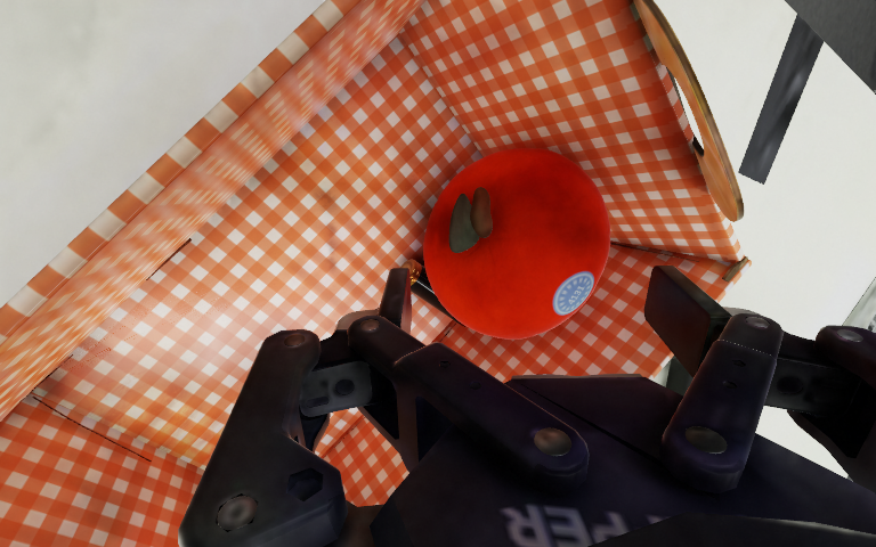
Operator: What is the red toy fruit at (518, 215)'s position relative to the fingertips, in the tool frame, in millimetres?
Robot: left: 2 millimeters, up: 21 millimeters, forward: 8 millimeters
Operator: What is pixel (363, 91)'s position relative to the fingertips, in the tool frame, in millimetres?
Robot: left: 66 millimeters, up: 64 millimeters, forward: 50 millimeters
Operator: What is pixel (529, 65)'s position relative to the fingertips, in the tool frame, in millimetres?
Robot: right: 1 millimeter, up: 74 millimeters, forward: 25 millimeters
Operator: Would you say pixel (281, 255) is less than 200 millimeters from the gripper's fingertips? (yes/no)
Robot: yes
